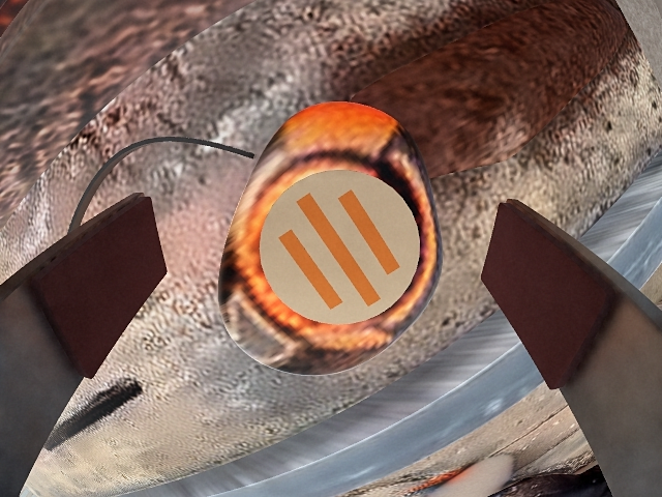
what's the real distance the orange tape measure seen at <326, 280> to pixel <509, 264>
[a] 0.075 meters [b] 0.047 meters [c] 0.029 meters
b
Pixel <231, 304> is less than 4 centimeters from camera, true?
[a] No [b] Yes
a
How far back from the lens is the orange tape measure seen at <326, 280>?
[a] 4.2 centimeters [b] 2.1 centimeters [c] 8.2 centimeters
c
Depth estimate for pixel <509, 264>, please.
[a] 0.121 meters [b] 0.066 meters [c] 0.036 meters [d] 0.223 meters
b
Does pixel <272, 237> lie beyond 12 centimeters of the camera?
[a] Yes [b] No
b
